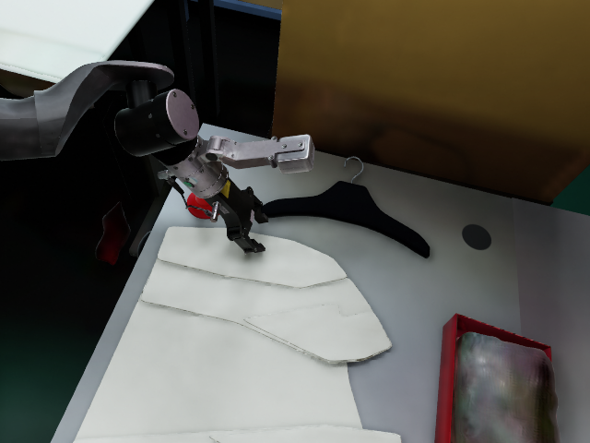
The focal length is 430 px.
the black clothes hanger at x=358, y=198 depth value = 784 mm.
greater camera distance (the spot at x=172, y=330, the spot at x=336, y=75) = The spot at x=336, y=75.
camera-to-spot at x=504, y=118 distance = 729 mm.
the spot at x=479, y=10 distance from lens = 594 mm.
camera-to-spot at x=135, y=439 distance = 549 mm.
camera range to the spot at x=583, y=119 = 699 mm.
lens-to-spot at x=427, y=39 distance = 644 mm.
